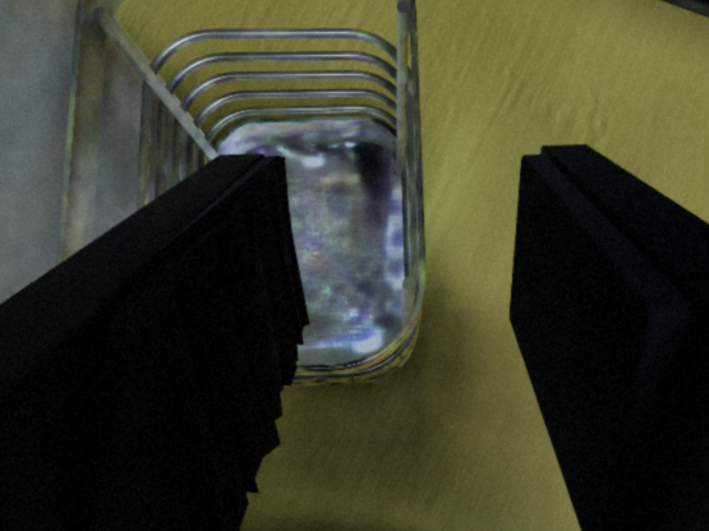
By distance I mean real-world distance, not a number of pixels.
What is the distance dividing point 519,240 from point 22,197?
115mm

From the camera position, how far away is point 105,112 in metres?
0.15

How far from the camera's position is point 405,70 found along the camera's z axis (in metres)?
0.15

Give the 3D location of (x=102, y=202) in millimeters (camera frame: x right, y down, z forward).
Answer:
(-68, -17, 156)

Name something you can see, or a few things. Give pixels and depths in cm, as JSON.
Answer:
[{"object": "wire basket", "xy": [368, 211], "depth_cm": 21.3}]

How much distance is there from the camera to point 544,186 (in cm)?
6.0

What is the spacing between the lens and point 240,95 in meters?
0.19

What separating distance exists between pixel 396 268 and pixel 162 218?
0.16 metres

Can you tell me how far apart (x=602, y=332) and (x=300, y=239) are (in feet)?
0.58

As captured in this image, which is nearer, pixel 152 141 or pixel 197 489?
pixel 197 489

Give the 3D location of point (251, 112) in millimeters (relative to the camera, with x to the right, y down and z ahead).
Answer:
(-36, -55, 204)

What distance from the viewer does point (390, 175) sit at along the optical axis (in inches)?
8.49

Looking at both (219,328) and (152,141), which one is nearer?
(219,328)

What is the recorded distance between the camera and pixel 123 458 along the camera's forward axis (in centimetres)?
3.5

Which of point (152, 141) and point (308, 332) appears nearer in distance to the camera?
point (152, 141)

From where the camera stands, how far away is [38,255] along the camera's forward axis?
14.1cm

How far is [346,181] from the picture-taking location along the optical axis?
217mm
